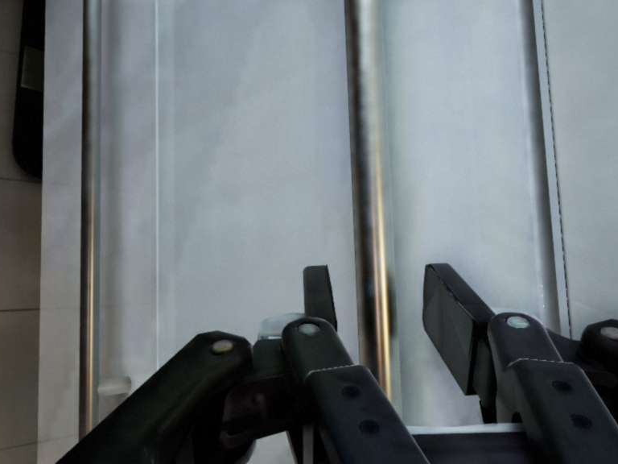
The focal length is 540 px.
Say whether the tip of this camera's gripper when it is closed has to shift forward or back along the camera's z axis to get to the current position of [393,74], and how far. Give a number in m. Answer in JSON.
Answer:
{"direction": "forward", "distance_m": 0.033}

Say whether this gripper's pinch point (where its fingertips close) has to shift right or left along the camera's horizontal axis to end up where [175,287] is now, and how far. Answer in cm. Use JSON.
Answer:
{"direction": "left", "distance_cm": 9.9}

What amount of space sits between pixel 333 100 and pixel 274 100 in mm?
40

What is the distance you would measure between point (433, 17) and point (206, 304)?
0.18 m

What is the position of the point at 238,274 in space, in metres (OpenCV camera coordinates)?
(-0.035, 0.021, 0.267)

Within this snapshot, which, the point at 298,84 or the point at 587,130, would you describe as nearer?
the point at 587,130

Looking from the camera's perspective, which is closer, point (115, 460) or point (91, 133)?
point (115, 460)

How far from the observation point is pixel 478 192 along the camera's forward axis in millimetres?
171

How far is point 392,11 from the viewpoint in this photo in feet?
0.66

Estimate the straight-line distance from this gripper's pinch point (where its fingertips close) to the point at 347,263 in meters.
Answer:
0.05

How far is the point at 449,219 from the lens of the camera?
0.585 ft

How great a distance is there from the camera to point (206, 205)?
0.29 metres

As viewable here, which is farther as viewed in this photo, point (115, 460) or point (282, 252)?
point (282, 252)

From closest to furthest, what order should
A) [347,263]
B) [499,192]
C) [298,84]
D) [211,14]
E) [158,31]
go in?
[499,192] → [347,263] → [298,84] → [211,14] → [158,31]

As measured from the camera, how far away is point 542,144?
0.17 m

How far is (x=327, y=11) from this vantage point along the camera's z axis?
0.745ft

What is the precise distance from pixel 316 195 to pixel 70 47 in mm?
356

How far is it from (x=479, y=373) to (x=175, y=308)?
0.721ft

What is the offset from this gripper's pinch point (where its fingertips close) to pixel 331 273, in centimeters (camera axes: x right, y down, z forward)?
(-1.1, -0.2, 5.3)

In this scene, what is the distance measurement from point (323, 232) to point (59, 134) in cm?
35.8

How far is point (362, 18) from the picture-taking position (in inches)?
6.70

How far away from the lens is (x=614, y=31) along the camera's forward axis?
14.2 centimetres

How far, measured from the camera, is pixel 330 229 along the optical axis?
0.22 m

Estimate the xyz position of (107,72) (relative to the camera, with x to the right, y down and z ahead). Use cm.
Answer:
(-15.3, -12.1, 40.5)

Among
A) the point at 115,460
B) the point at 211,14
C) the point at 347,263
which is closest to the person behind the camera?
the point at 115,460

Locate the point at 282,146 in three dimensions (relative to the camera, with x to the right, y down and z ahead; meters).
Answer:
(-0.012, -0.039, 0.246)

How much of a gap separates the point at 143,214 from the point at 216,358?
0.26 meters
